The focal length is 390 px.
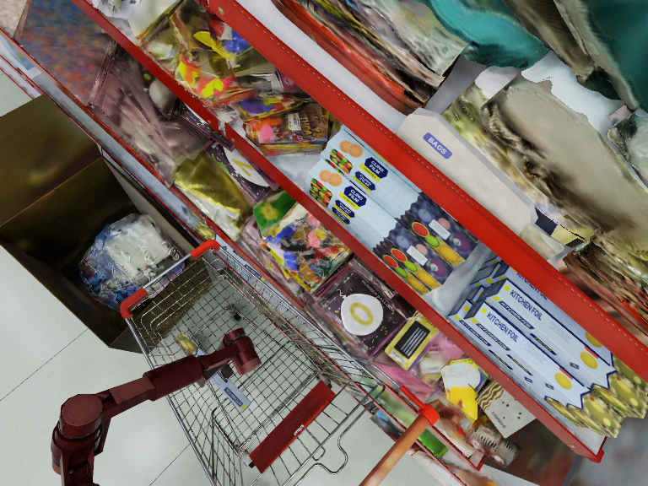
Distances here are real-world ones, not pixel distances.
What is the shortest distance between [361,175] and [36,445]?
159.3 cm

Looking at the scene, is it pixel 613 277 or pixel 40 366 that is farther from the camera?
pixel 40 366

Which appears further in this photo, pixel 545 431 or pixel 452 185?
pixel 545 431

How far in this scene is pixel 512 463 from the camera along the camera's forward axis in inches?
46.55

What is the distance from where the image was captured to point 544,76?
0.433 m

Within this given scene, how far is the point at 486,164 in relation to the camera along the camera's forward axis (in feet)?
1.536

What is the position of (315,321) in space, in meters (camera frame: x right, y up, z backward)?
(-0.021, -0.200, -1.003)

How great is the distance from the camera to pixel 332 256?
3.357 ft

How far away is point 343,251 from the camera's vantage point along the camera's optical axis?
102.4 cm

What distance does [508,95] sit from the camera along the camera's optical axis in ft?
1.408

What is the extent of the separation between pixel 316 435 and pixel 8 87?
213.2cm

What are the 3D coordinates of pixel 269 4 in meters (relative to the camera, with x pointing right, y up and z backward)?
(-0.076, 0.334, -0.549)

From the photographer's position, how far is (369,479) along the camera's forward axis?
79.9 cm

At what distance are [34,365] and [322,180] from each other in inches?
58.56

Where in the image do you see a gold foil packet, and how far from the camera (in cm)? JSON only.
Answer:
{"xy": [226, 195], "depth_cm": 108.0}

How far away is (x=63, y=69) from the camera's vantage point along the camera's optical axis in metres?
1.086

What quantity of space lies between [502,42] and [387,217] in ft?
1.145

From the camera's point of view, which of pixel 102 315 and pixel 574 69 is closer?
pixel 574 69
